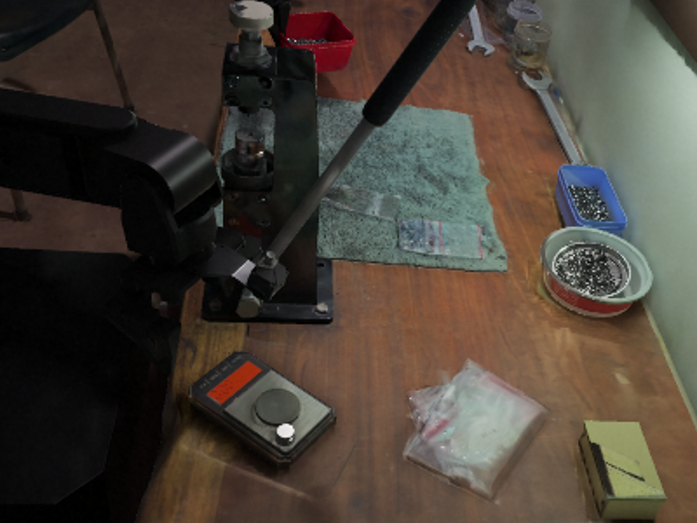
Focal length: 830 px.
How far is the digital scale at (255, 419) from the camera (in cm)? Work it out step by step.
Real size ≈ 8.5 cm
Edge pixels: (237, 439), (283, 374)
Apparent size = √((283 − 237)² + (439 − 374)²) = 80 px
Depth = focal length × real size ÷ apparent size = 830 × 8.5 ÷ 80 = 88.2 cm
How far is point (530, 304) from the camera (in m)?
1.048
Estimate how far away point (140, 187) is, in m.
0.670
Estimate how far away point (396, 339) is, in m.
0.963
